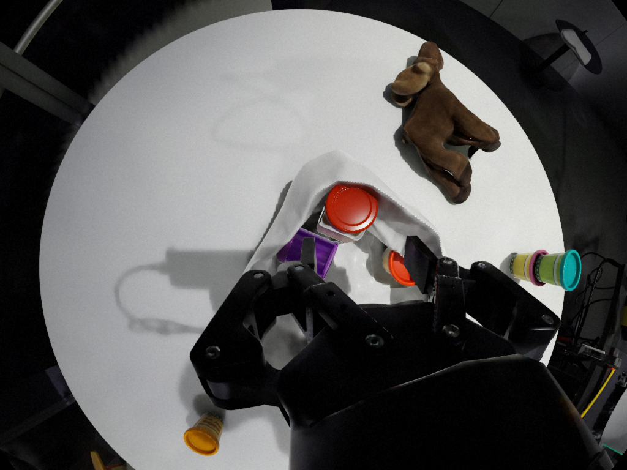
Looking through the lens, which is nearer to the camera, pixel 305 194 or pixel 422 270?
pixel 422 270

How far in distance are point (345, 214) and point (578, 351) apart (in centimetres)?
52.1

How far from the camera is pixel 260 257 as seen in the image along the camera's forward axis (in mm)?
244

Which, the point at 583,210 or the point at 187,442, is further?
the point at 583,210

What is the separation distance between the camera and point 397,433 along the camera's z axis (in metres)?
0.031

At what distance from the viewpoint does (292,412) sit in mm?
57

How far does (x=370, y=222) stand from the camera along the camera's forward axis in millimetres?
206

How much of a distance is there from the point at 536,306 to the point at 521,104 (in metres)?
1.721

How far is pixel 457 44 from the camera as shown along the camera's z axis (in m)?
1.091

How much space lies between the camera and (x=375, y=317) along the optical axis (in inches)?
3.51

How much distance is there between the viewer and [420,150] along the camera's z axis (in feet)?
0.930

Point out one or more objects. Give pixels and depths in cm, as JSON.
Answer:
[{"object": "play dough tub", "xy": [215, 422], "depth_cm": 28.2}, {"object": "brown toy animal", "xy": [433, 130], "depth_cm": 27.9}]

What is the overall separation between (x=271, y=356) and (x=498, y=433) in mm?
261

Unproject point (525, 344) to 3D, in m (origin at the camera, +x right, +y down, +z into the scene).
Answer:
(0.082, 0.043, 0.072)

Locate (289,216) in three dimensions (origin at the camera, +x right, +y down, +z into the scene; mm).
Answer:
(-21, -16, 236)

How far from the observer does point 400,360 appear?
69 millimetres

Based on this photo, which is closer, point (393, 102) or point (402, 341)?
point (402, 341)

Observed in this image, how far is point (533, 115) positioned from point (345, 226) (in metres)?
1.721
